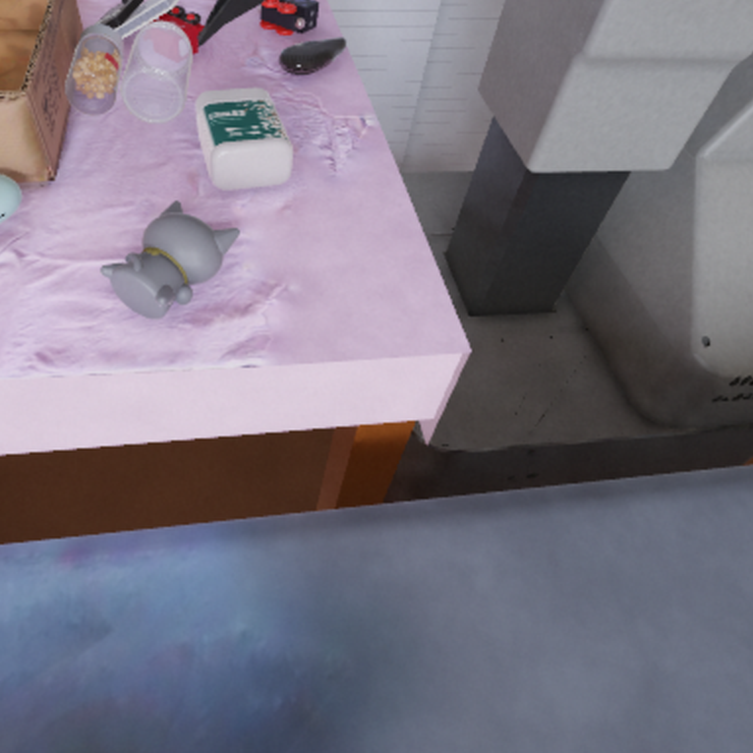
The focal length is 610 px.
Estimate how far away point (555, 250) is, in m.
0.716
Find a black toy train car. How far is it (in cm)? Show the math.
Pixel: (270, 12)
Opposite edges: (260, 14), (318, 14)
Apparent size = 318 - 260 = 58 px
Real size ≈ 6.3 cm
Depth = focal length × real size / apparent size = 610 × 6.3 / 58 = 66.3 cm
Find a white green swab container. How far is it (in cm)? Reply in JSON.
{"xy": [262, 146], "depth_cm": 44.1}
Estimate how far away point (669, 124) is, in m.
0.573
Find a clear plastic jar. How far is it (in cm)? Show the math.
Pixel: (160, 77)
Opposite edges: (126, 67), (188, 77)
Apparent size = √((188 - 126)² + (77 - 67)²) = 63 px
Real size ≈ 5.0 cm
Depth = focal length × real size / apparent size = 610 × 5.0 / 63 = 48.4 cm
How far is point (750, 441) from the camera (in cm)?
72.5
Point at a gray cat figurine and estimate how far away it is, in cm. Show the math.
Pixel: (146, 291)
Opposite edges: (124, 304), (209, 226)
Apparent size = √((209 - 124)² + (304 - 226)²) = 115 px
Real size ≈ 7.1 cm
Depth = focal length × real size / apparent size = 610 × 7.1 / 115 = 37.7 cm
